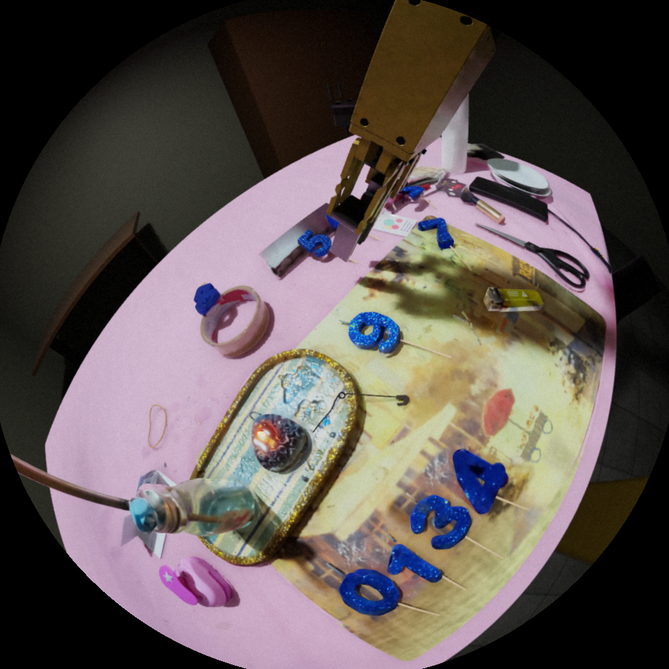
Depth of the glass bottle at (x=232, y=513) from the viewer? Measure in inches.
5.5 inches
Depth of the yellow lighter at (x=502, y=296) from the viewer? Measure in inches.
8.7 inches
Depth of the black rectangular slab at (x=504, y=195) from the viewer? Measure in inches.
12.4 inches
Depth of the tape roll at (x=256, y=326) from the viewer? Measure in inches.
10.2 inches
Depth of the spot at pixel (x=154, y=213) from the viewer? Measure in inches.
51.9 inches
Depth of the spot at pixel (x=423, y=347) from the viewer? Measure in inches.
8.6 inches
